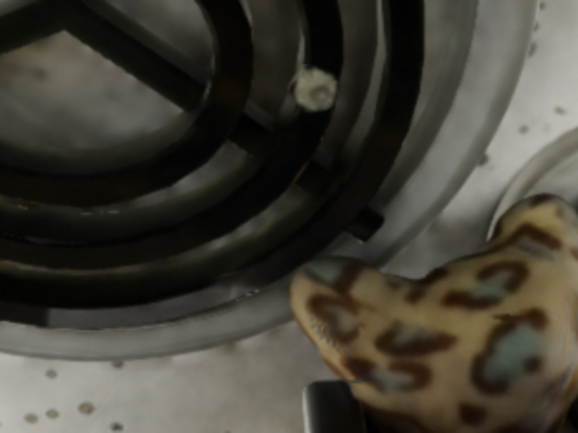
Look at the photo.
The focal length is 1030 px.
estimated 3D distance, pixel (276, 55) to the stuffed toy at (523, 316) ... 5 centimetres.
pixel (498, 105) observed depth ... 15 centimetres.
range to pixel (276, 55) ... 15 centimetres.
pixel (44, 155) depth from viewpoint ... 15 centimetres.
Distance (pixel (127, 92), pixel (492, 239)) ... 6 centimetres.
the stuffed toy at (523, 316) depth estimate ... 15 centimetres.
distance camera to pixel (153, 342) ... 17 centimetres.
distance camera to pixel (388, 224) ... 16 centimetres.
